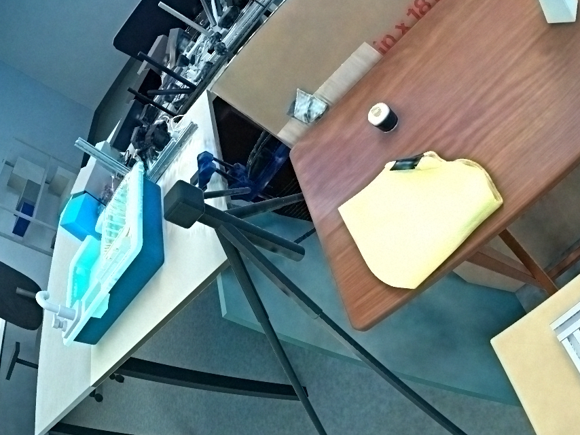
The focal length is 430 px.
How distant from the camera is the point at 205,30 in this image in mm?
1218

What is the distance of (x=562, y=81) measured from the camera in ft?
1.237

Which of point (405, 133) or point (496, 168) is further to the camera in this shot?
point (405, 133)

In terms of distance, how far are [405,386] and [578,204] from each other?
65.3 cm

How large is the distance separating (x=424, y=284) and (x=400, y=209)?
0.089 meters

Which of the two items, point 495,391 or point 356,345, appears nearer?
point 356,345

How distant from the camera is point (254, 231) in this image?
500mm

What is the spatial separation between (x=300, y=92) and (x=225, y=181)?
23.6cm

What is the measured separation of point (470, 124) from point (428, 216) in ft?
0.401

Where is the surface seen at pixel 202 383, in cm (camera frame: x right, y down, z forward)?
(-23.9, 45.7, 111.7)

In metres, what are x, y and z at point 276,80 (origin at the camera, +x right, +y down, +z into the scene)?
(-0.021, -0.207, 0.634)

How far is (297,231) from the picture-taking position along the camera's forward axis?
846mm

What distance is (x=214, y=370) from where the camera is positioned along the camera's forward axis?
1.789m

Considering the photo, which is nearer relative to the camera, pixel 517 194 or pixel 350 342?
pixel 517 194

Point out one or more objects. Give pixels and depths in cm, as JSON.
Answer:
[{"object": "white shaker", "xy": [563, 1], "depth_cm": 35.9}, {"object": "yellow folded cloth", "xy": [435, 216], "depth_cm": 42.8}]

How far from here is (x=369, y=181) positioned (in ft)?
1.785

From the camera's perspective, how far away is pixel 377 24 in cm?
58.7

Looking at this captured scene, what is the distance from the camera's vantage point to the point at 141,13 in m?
1.564
